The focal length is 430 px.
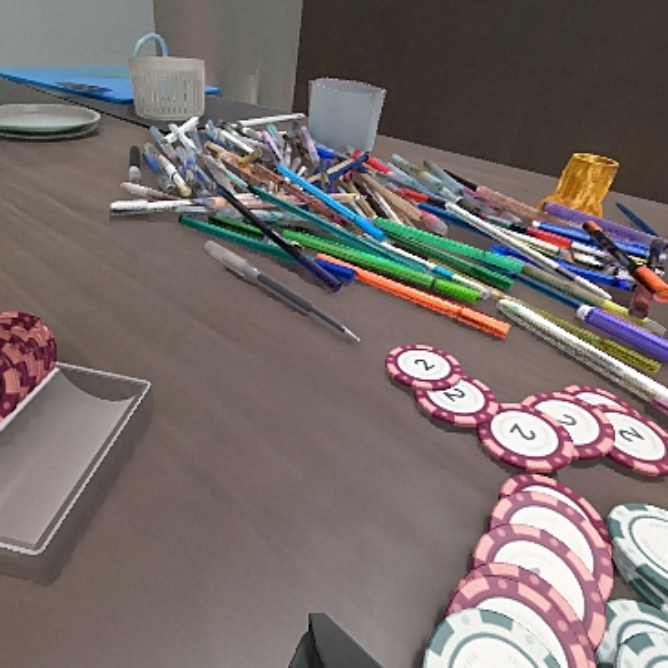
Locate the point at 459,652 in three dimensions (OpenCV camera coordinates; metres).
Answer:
(0.034, 0.088, 0.131)

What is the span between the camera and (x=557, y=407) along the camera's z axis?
22.8 centimetres

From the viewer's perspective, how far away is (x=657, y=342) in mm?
290

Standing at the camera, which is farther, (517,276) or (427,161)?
(427,161)

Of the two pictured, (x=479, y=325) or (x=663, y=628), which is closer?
(x=663, y=628)

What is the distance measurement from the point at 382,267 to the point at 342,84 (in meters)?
0.453

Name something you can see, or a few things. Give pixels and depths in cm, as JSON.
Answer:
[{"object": "red poker chip", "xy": [574, 409], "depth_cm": 22.6}, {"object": "blue folder", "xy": [108, 83], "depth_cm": 80.3}, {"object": "clear plastic chip tray", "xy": [10, 468], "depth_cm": 14.9}, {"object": "orange felt pen", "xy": [457, 313], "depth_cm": 28.9}]

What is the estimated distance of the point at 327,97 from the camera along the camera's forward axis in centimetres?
56.0

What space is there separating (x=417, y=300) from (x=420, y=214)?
0.143 meters

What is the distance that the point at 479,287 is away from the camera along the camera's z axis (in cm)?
32.0

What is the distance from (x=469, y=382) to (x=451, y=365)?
12 mm

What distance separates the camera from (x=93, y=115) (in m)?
0.560

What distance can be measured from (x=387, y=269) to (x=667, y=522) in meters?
0.204

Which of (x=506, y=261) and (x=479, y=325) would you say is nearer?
(x=479, y=325)

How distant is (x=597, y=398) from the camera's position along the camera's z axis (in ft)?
0.807

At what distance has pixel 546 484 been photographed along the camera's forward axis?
0.637 feet

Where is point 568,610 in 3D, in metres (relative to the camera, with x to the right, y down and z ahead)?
(0.071, 0.084, 0.148)

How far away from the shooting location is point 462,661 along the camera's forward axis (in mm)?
129
